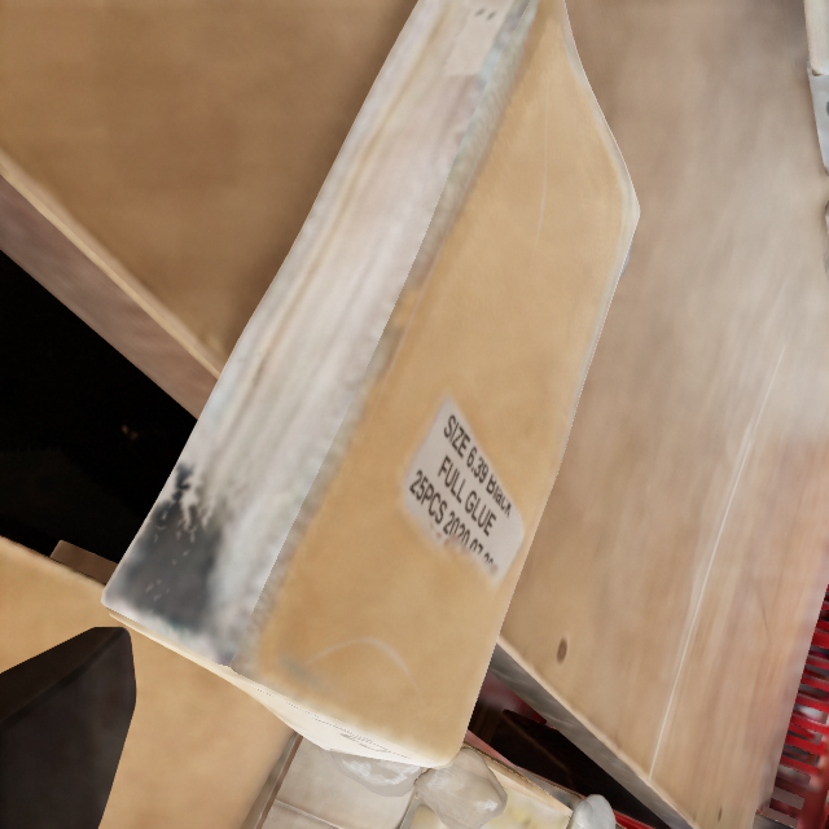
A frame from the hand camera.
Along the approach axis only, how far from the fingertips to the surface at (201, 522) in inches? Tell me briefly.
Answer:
Around 2.4 inches forward.
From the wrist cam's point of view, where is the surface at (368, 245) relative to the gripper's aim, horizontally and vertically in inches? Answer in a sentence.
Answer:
Slide 0.7 inches left and 1.7 inches up.
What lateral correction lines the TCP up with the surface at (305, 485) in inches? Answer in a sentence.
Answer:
That's 1.1 inches left.
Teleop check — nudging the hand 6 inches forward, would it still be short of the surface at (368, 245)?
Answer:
No.
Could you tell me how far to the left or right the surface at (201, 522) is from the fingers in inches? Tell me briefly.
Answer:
For the surface at (201, 522): 1.9 inches left.
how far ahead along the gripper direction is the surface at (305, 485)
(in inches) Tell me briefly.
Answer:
About 2.2 inches, forward only.
